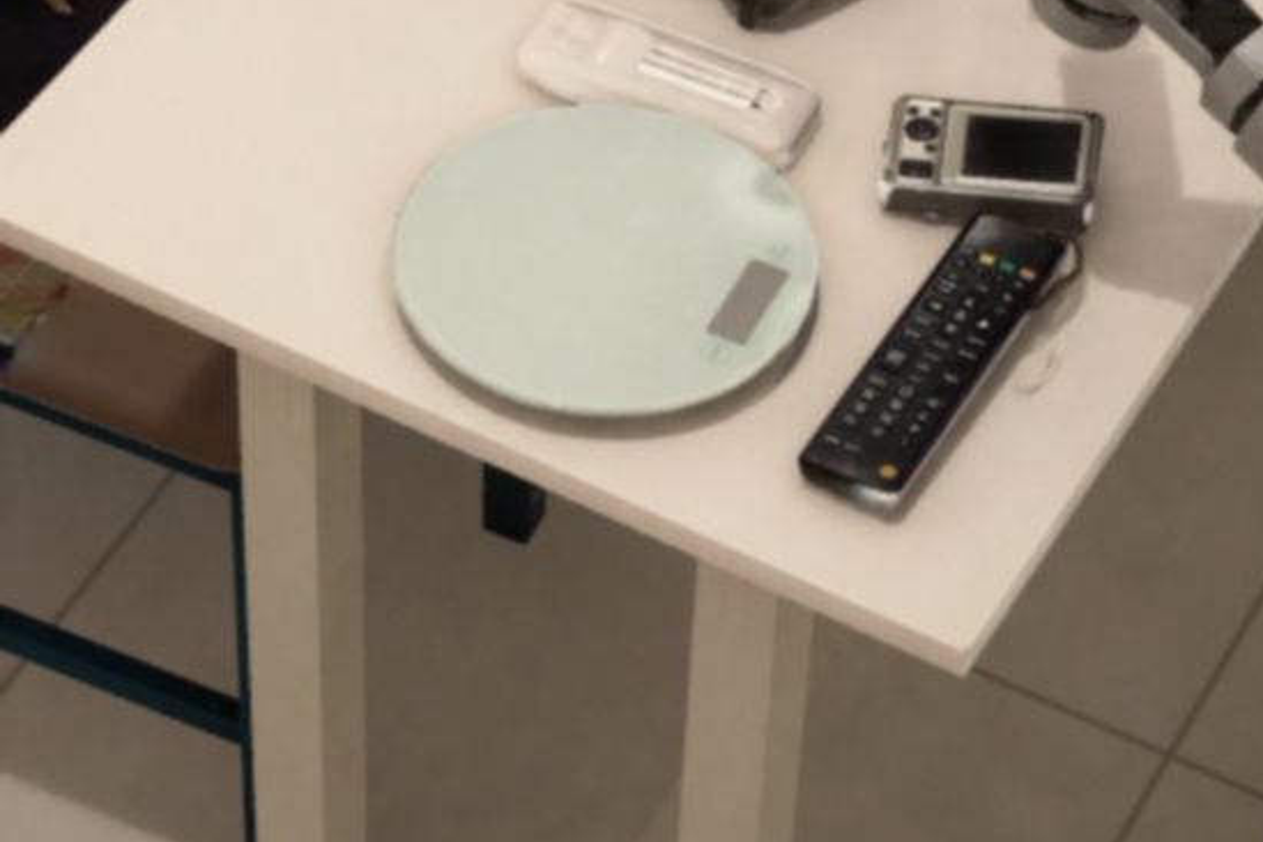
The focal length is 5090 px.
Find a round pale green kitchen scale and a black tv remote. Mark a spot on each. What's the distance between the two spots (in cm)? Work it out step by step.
Round pale green kitchen scale: at (638, 235), depth: about 225.0 cm
Black tv remote: at (914, 396), depth: about 219.4 cm
Difference across the image: about 13.8 cm
Depth difference = 225.0 - 219.4 = 5.6 cm
Total distance = sqrt(difference across the image^2 + depth difference^2) = sqrt(13.8^2 + 5.6^2) = 14.9 cm
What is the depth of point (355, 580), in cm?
248.3
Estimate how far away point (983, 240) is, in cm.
225.9
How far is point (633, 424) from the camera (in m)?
2.197
